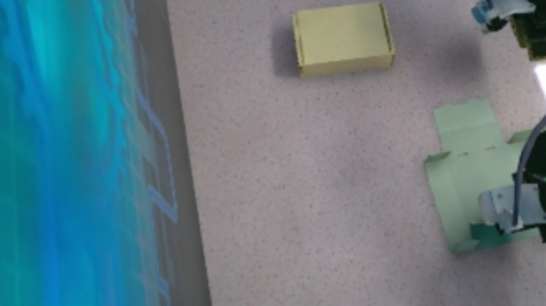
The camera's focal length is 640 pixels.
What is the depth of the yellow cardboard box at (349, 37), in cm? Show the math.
True size ≈ 15.5 cm
Edge pixels: (296, 45), (390, 32)
Size in pixels = √((390 - 296)² + (45 - 32)²) = 95 px
Distance from the camera = focal length × true size / size in pixels = 640 × 15.5 / 95 = 104.4 cm
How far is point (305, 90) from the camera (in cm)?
103.8
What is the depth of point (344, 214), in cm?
95.4
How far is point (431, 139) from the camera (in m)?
1.01
